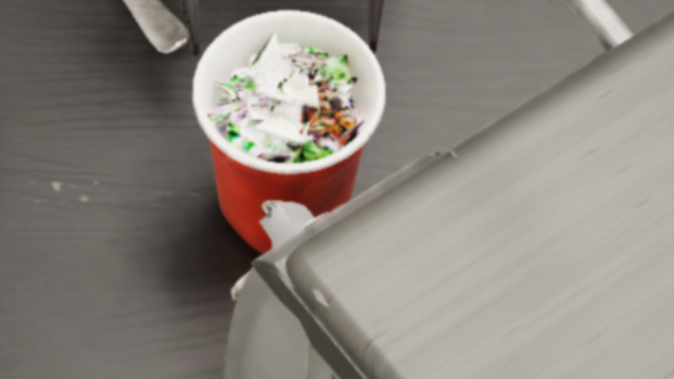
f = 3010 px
Operator: I want to know how far the surface at column 515, row 353 is from the surface at column 18, row 77. Reply in plain English.
Robot: I'd say 15.1in.
Operator: Tell me the distance from the camera to the surface at column 634, row 297. Reply in plain English.
Robot: About 41.9in from the camera.
Operator: Depth to the surface at column 358, row 18, please. Reply in plain English.
Robot: The camera is 54.2in from the surface at column 358, row 18.
Operator: Answer this for the image: the surface at column 536, row 100 closer to the camera than the surface at column 18, row 77? Write 1 for yes and 0 for no.
Robot: 1
Operator: So how far away from us is the surface at column 614, row 156 in this picture? Reply in plain English.
Robot: Its depth is about 43.1in.
Operator: How far back from the lens is the surface at column 515, row 353? Reply in plain English.
Robot: Around 41.4in.
Operator: Depth reading at the surface at column 446, row 271? Reply in plain English.
Robot: Maybe 42.0in.
